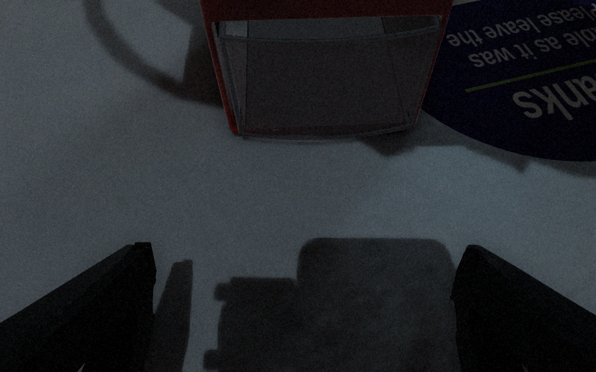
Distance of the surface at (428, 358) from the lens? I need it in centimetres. 11.1 centimetres.
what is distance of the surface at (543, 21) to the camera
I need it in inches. 7.0 inches.
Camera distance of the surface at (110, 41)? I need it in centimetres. 17.7 centimetres.
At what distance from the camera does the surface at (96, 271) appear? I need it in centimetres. 8.1 centimetres.
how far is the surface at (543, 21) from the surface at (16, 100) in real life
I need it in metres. 0.206 metres.
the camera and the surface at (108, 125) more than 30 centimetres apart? No.
